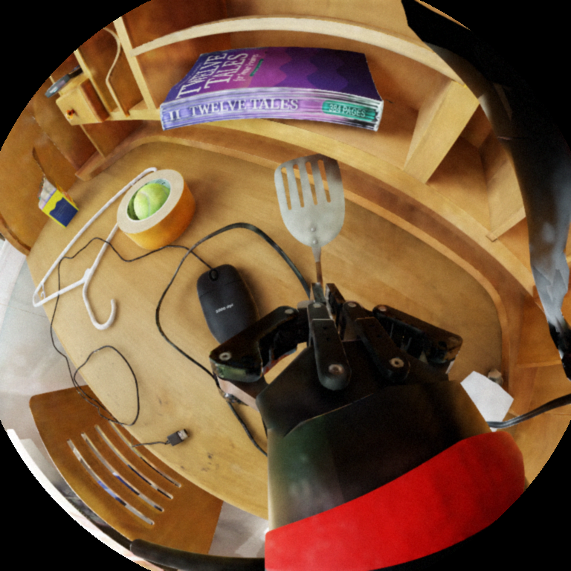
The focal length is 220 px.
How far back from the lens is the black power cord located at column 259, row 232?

The camera is 25.1 centimeters from the black power cord located at column 259, row 232.

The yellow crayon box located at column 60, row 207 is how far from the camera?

Somewhere near 26.5 centimeters.

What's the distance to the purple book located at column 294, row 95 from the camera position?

I'd say 10.6 centimeters.

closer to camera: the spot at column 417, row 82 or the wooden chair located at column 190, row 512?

That's the spot at column 417, row 82.

